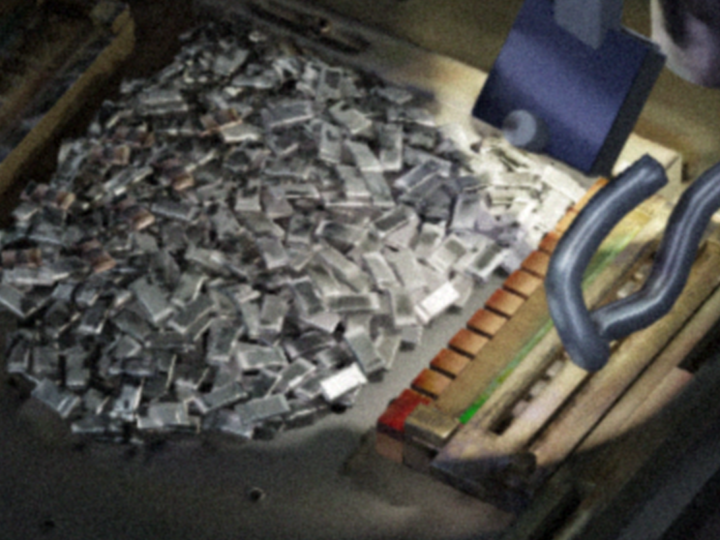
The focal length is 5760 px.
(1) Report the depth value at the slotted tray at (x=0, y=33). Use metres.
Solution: 2.08 m.
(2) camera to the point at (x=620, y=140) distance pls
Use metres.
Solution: 1.86 m.
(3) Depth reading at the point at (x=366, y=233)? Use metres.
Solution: 2.00 m.
